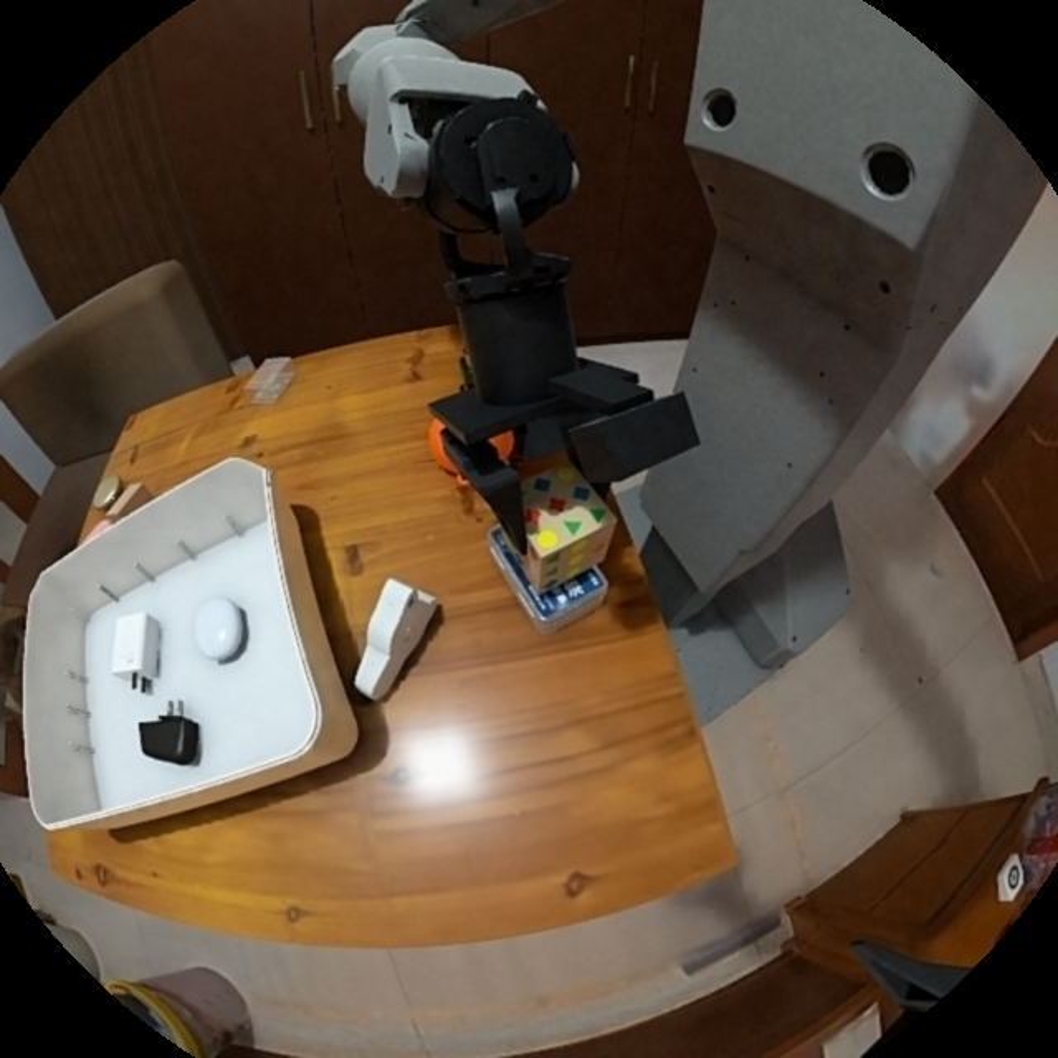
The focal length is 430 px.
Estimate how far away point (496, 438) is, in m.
0.377
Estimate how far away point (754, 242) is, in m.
0.243
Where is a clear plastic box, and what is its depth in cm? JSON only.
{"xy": [268, 377], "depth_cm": 45.2}
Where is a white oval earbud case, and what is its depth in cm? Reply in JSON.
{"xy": [222, 635], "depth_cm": 27.8}
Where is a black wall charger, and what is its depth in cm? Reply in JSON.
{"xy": [157, 743], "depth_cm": 22.3}
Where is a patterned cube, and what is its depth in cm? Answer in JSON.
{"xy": [571, 513], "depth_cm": 26.5}
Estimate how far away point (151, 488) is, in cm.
39.3
